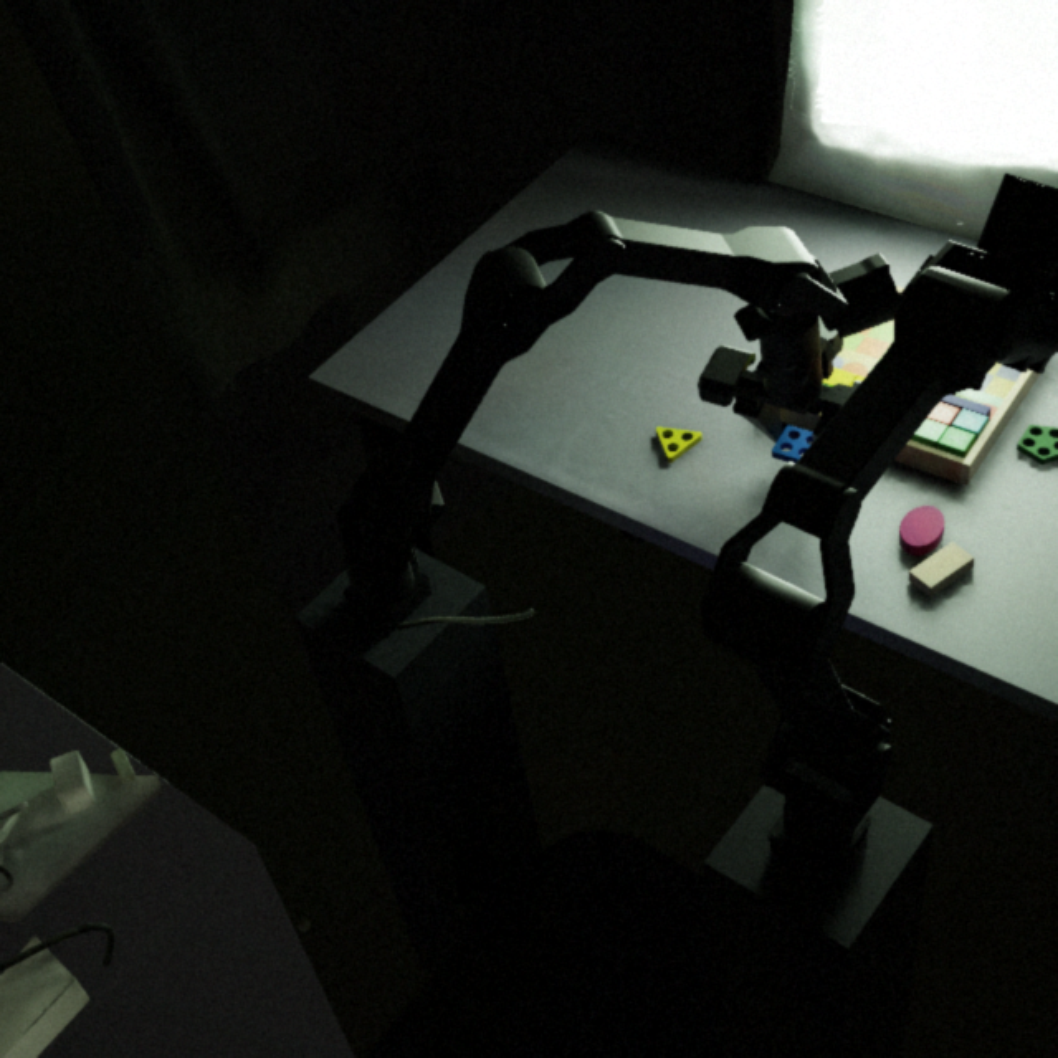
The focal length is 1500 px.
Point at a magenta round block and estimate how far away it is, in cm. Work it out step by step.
Pixel: (919, 528)
Edge pixels: (899, 530), (943, 530)
Apparent span = 943 − 899 = 44 px
Physical span ≈ 4.3 cm
Depth = focal length × physical span ÷ apparent span = 1500 × 4.3 ÷ 44 = 146.6 cm
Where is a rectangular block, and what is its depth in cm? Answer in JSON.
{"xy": [934, 579], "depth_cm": 144.0}
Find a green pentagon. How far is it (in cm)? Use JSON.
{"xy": [1040, 443], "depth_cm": 155.5}
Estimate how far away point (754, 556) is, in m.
1.508
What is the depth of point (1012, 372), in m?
1.637
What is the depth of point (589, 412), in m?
1.685
